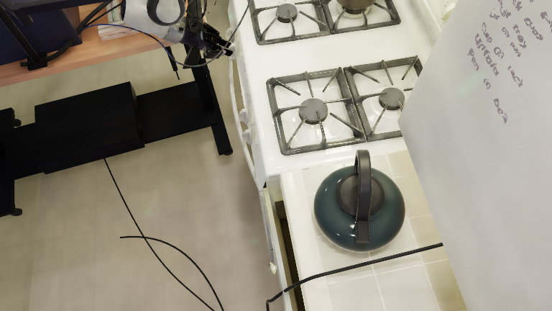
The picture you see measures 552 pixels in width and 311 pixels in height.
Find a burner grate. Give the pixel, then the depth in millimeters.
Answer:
(318, 7), 1430 millimeters

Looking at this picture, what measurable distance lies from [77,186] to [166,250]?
592 millimetres

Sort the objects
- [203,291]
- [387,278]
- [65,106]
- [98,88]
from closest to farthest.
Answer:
[387,278]
[203,291]
[65,106]
[98,88]

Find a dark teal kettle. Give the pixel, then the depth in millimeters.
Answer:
(357,239), 909 millimeters

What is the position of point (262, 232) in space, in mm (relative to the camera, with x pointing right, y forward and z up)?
(-61, 2023, -352)

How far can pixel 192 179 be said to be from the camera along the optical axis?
218.3 centimetres

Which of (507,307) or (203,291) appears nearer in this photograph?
(507,307)

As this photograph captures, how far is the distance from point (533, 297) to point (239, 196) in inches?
63.98

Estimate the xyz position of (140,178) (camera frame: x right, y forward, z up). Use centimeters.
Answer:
(-67.2, 220.3, -11.6)

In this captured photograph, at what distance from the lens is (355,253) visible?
3.336 feet

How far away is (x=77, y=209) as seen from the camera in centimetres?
213.9

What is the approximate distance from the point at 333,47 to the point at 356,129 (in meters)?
0.33

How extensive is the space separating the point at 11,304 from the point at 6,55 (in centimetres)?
113.8

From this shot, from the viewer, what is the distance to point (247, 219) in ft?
6.75

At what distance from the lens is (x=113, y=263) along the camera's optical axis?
1994mm

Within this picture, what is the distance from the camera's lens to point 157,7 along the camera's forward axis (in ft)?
3.74

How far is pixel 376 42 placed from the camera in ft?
4.45

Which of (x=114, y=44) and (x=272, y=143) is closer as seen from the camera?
(x=272, y=143)

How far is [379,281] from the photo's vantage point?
98.2 cm
